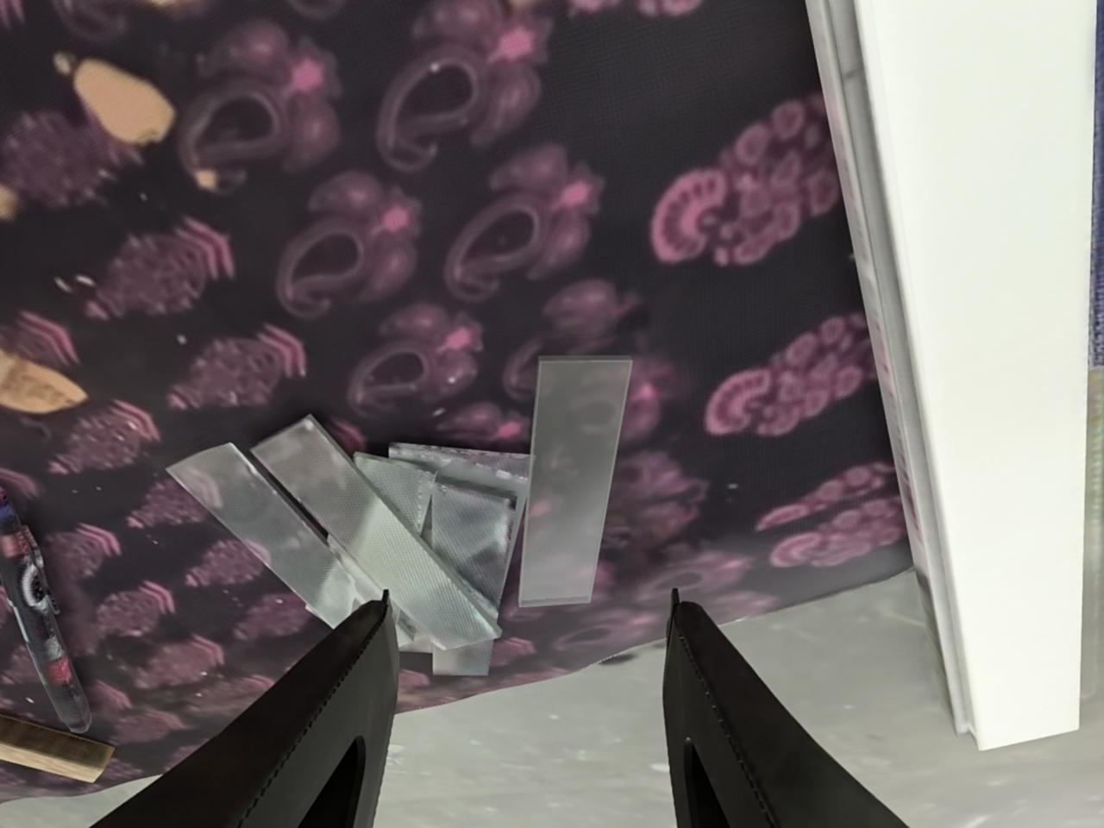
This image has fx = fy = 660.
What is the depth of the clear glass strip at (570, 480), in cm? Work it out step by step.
Physical span ≈ 2.7 cm
Edge pixels: (528, 477), (610, 484)
Span in pixels = √((610 − 528)² + (484 − 477)²) = 82 px
Depth = focal length × physical span ÷ span in pixels = 660 × 2.7 ÷ 82 = 21.7 cm
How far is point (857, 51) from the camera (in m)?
0.133
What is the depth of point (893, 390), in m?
0.191
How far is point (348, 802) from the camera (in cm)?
8.6
